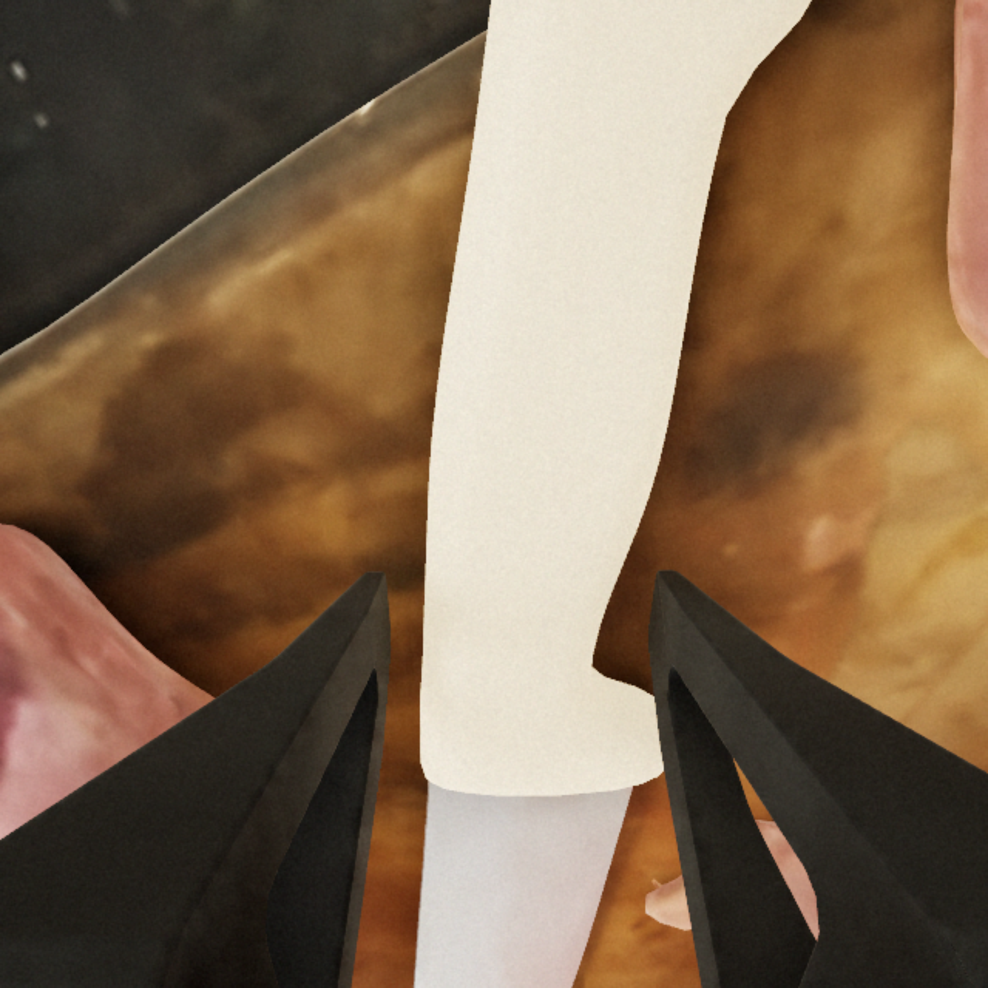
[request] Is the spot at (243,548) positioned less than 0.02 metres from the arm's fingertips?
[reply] No.
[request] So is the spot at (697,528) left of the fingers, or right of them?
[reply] right
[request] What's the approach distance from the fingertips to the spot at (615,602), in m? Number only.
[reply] 0.008
